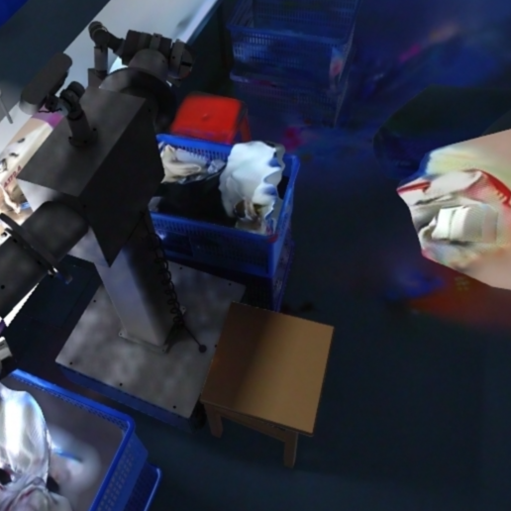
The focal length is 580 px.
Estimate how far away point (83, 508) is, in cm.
169.4
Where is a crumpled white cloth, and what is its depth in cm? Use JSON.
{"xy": [261, 156], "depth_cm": 223.3}
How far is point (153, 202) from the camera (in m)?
2.300
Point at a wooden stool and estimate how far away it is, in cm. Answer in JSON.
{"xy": [282, 392], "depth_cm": 183.7}
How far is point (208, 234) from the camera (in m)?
2.156
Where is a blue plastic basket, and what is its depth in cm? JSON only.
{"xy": [208, 258], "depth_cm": 230.1}
